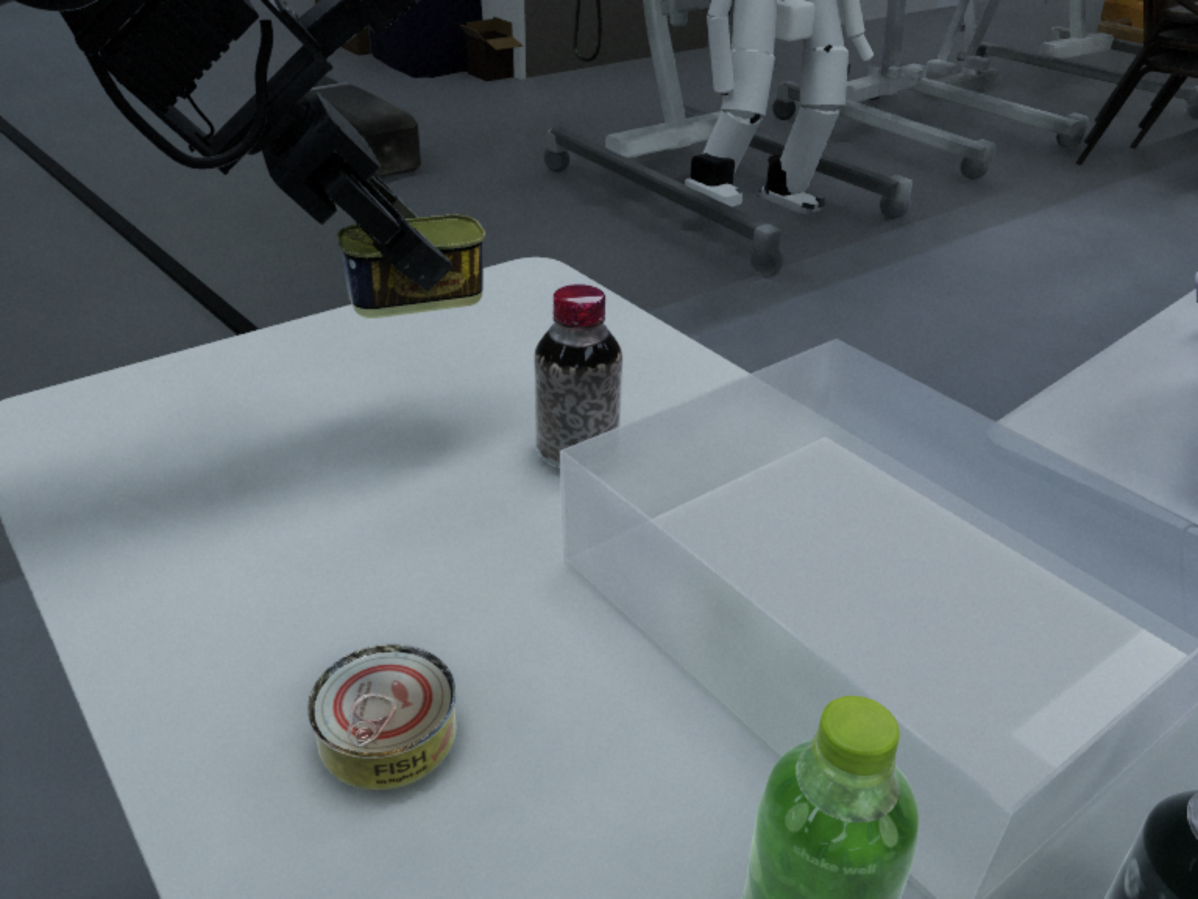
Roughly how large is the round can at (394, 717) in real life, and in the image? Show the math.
Physical size ≈ 7.7 cm
Opposite edges: (308, 717), (455, 717)
Size in the image = 455 − 308 = 147 px
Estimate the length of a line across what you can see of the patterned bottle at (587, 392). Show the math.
Physical size ≈ 6.3 cm
Opposite edges: (535, 392), (620, 392)
Size in the image = 620 − 535 = 85 px
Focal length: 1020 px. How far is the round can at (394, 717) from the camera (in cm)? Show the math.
Depth = focal length × physical size ÷ size in the image = 1020 × 7.7 ÷ 147 = 53.4 cm
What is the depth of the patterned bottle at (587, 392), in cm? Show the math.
Depth = focal length × physical size ÷ size in the image = 1020 × 6.3 ÷ 85 = 75.6 cm
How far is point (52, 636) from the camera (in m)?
0.624
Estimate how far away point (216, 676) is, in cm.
60.0
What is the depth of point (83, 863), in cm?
136.1
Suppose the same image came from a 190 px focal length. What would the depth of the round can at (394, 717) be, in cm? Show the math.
Depth = focal length × physical size ÷ size in the image = 190 × 7.7 ÷ 147 = 10.0 cm
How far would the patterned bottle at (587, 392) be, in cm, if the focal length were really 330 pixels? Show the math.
Depth = focal length × physical size ÷ size in the image = 330 × 6.3 ÷ 85 = 24.5 cm
